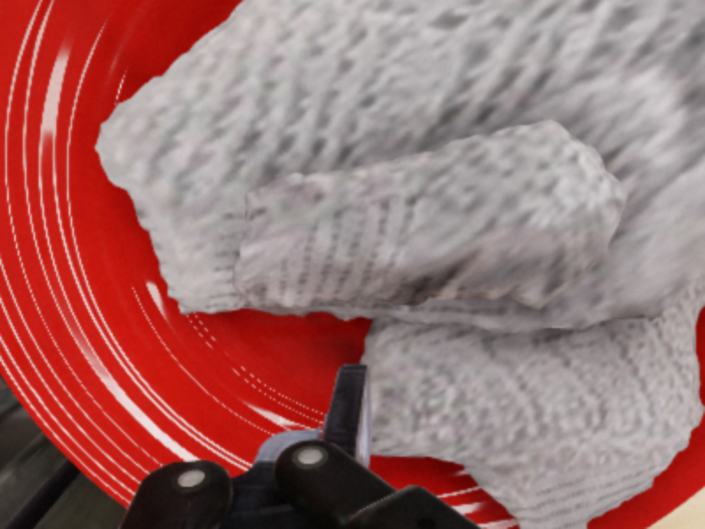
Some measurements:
closer to camera: the point at (x=134, y=480) or the point at (x=702, y=168)? Answer: point at (x=702, y=168)
How far does the camera sit from the point at (x=527, y=36) in centimeters? Just the number. Answer: 12.9
What's the range from the camera to the point at (x=517, y=163) in centimeters? Just the number. Answer: 12.6
Give an estimate of the distance between the point at (x=134, y=480) and the point at (x=527, y=36). I need it in centimeters. Just the number. Answer: 17.8
From where this photo was taken, how far away is the point at (x=279, y=274) in centimeters? Just the number. Answer: 16.4
What is the distance between the point at (x=702, y=168) and the point at (x=517, y=163), measured point to point in centimeters? Just the number. Answer: 3.8
Which one's nearer, the point at (x=603, y=485) or the point at (x=305, y=238)? Answer: point at (x=305, y=238)
Could you tell me how far apart the point at (x=279, y=274) and the point at (x=305, y=238) really are in centimeters? Just the number. Answer: 1.5
